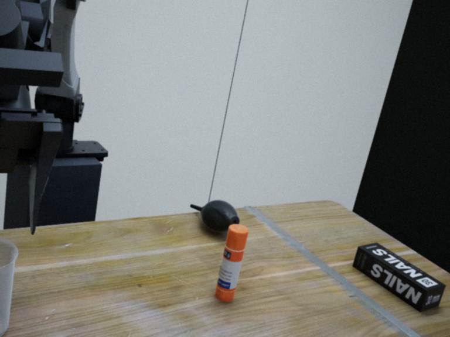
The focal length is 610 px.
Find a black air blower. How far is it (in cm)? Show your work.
Position in the image: (221, 209)
Endpoints: (203, 222), (229, 203)
Size in pixels = sqrt((229 - 203)^2 + (222 - 203)^2) = 32 px
True size: about 5.3 cm
Depth = focal length * true size / size in pixels = 610 * 5.3 / 32 = 101.0 cm
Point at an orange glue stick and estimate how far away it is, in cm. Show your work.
Position in the image: (228, 275)
Endpoints: (219, 271), (238, 276)
Size in pixels = sqrt((238 - 219)^2 + (276 - 271)^2) = 20 px
True size: about 2.6 cm
Depth = focal length * true size / size in pixels = 610 * 2.6 / 20 = 79.3 cm
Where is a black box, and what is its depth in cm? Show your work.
Position in the image: (389, 274)
Endpoints: (356, 251), (439, 303)
Size in pixels = sqrt((439 - 356)^2 + (303 - 251)^2) = 98 px
True size: about 14.4 cm
Depth = focal length * true size / size in pixels = 610 * 14.4 / 98 = 89.6 cm
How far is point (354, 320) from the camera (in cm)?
82.7
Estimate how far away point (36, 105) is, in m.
1.135
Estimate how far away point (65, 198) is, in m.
1.176
